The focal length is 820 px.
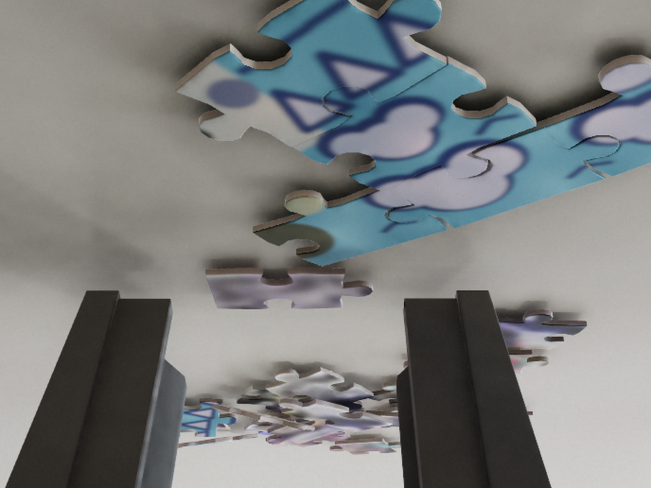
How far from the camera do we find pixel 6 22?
0.07m

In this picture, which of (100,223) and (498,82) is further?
(100,223)

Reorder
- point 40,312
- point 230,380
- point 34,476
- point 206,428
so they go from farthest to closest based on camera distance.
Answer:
point 206,428
point 230,380
point 40,312
point 34,476

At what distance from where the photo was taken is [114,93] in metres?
0.08

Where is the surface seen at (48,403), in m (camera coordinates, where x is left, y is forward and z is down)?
(0.035, 0.103, 0.020)

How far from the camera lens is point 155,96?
79mm

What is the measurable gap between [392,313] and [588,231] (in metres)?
0.04

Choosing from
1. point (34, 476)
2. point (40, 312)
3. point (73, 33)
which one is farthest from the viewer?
point (40, 312)

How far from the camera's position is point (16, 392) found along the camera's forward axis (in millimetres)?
191

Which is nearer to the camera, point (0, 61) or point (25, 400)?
point (0, 61)

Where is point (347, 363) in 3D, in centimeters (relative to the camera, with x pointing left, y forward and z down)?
(-0.5, 17.0, 2.5)

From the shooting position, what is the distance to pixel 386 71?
72 millimetres

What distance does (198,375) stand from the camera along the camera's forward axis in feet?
0.59

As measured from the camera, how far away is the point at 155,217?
0.10m

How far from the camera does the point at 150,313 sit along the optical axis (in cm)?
11.5

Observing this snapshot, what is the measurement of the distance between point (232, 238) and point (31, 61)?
0.04 m

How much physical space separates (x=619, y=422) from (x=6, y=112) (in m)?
0.20

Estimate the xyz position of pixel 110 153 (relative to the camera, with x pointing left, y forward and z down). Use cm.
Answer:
(2.4, 9.0, -1.0)

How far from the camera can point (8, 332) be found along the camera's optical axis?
0.488 feet

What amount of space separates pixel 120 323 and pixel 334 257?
3.1 cm

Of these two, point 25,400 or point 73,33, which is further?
point 25,400

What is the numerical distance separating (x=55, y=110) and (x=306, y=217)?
0.03 meters
